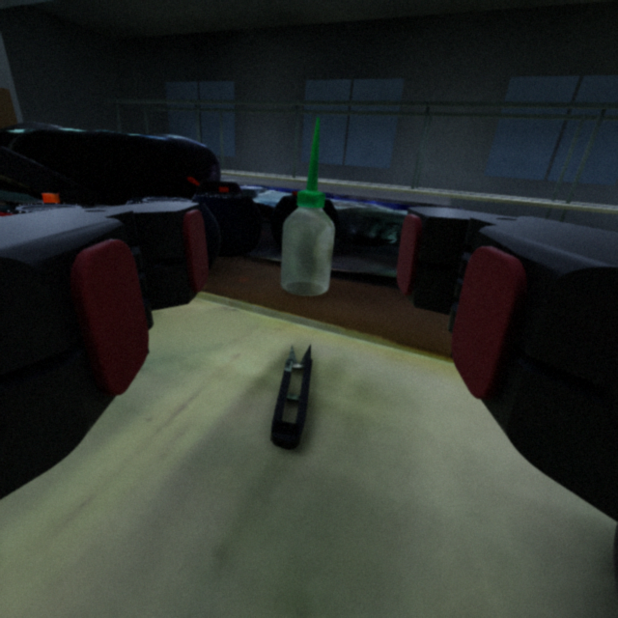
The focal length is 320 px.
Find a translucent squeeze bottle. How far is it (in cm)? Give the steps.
Position in the image: (305, 267)
Edges: (303, 295), (310, 207)
Size in pixels = √((310 − 303)² + (295 − 207)²) = 88 px
Actual size ≈ 10.5 cm
Depth = focal length × actual size / size in pixels = 320 × 10.5 / 88 = 38.2 cm
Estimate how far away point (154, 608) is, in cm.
12.4
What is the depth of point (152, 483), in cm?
17.2
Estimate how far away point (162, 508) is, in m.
0.16
